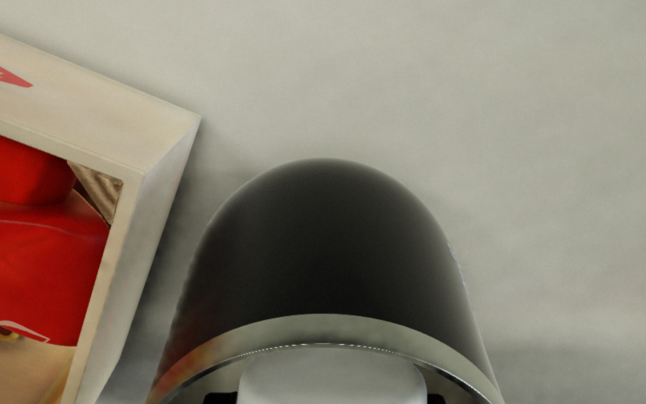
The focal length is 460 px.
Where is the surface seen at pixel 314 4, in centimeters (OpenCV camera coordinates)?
(-0.3, -6.8, 16.1)

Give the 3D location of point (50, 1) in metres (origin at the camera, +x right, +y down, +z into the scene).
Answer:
(-0.095, -0.070, 0.161)

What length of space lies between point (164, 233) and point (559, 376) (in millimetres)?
201

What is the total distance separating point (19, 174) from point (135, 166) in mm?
45

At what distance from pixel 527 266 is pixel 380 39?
0.117 meters

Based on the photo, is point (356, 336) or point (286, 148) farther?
point (286, 148)

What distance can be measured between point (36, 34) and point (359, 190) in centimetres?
13.2

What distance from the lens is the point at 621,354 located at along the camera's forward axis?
0.736 ft

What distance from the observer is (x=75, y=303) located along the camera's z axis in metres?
0.154

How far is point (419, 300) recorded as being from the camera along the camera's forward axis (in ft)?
0.304

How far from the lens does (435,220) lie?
0.141 m

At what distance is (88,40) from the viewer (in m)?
0.166

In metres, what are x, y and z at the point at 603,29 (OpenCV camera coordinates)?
(0.098, -0.060, 0.165)

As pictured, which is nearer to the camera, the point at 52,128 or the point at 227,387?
the point at 52,128

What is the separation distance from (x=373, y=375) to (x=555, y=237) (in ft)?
0.462

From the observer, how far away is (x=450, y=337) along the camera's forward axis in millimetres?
88

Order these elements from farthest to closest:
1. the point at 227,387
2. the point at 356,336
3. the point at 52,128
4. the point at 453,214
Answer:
the point at 453,214
the point at 227,387
the point at 52,128
the point at 356,336

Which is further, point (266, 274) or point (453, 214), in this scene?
point (453, 214)

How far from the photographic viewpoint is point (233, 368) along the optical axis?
156 millimetres

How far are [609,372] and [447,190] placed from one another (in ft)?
0.431

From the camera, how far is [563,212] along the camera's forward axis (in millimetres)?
194

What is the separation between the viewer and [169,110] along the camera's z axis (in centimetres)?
16.6

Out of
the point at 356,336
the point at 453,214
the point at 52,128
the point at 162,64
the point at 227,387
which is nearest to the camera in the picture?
the point at 356,336
